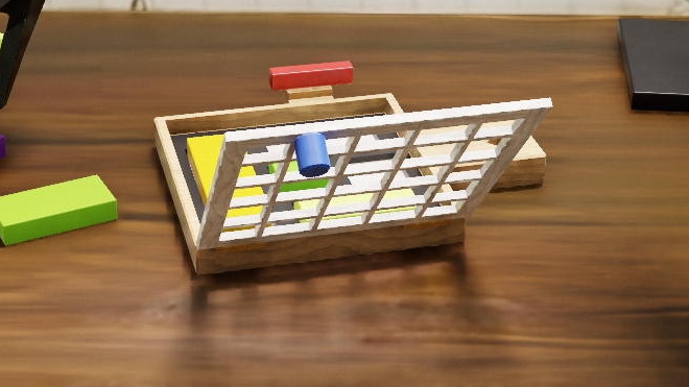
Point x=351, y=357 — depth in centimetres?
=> approximately 64.9 cm
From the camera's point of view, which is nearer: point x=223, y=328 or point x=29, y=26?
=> point x=223, y=328
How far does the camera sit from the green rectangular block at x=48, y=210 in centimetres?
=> approximately 72.7 cm
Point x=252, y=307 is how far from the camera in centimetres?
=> approximately 67.9 cm
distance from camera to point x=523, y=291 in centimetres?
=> approximately 69.4 cm
